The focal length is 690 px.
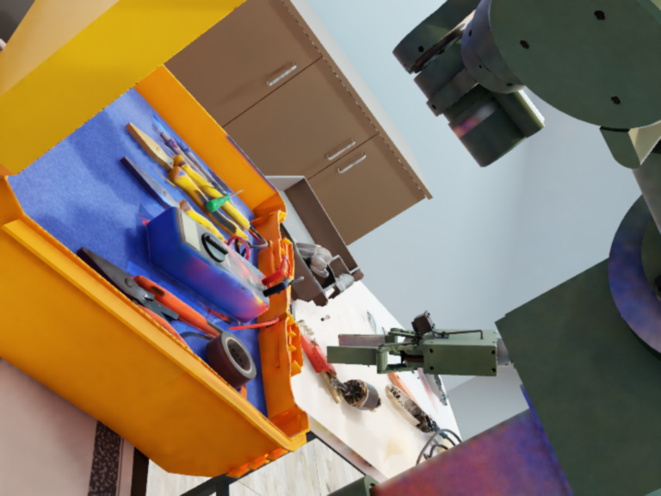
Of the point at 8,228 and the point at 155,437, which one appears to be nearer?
the point at 8,228

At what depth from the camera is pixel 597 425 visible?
451mm

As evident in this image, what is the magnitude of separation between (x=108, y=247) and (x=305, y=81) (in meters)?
2.063

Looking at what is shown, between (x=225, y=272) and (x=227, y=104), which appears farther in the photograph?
(x=227, y=104)

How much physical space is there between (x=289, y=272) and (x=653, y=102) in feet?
1.908

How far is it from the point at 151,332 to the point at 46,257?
0.328ft

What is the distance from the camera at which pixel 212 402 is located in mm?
591

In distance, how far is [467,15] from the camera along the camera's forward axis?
22.48 inches

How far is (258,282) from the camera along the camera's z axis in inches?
29.50

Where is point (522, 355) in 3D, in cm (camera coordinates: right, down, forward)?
(14.4, 8.0, 51.9)

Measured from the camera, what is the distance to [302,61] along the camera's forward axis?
2.523 m

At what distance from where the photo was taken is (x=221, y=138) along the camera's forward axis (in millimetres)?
914

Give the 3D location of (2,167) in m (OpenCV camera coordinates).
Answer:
(-0.209, -0.051, 0.440)

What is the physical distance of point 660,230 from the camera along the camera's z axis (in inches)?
15.86

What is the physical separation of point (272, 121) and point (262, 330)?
197.1 centimetres

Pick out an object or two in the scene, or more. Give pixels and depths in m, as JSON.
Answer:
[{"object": "motor armature", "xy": [355, 391], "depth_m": 0.989}, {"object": "grey power tool housing", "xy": [404, 406], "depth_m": 1.204}, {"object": "blue multimeter", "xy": [196, 247], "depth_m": 0.663}, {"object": "black tape roll", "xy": [235, 372], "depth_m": 0.636}]

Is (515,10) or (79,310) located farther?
(79,310)

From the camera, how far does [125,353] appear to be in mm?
550
